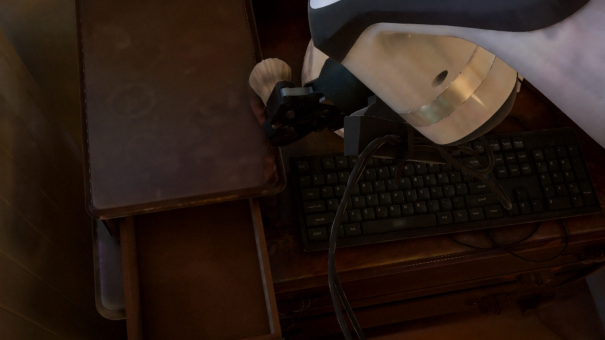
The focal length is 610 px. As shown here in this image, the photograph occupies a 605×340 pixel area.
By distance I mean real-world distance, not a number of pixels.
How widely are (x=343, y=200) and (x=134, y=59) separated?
16.86 inches

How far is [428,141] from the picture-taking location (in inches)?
23.81

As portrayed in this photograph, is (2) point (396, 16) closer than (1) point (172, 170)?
Yes

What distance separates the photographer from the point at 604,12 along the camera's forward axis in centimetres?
27.1

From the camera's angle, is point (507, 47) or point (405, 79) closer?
point (507, 47)

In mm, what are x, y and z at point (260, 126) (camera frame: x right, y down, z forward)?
(-54, -57, 790)

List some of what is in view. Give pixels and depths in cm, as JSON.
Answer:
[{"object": "dark wooden furniture", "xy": [500, 296], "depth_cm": 143.6}, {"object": "keyboard cable", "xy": [561, 221], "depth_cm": 89.5}]

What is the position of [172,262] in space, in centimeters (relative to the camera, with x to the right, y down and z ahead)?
(-17.3, 12.3, 81.2)

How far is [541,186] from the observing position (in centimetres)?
89.9

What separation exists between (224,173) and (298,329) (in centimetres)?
72.5

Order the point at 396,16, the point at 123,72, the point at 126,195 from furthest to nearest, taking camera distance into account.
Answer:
the point at 123,72, the point at 126,195, the point at 396,16

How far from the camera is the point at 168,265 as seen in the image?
31.90 inches

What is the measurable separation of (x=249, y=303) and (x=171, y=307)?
0.330ft

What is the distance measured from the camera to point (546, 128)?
0.967 metres

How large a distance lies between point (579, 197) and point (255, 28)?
0.533 metres

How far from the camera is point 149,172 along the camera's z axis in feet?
2.460

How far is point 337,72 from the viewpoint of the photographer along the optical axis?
0.617m

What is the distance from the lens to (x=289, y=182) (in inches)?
35.11
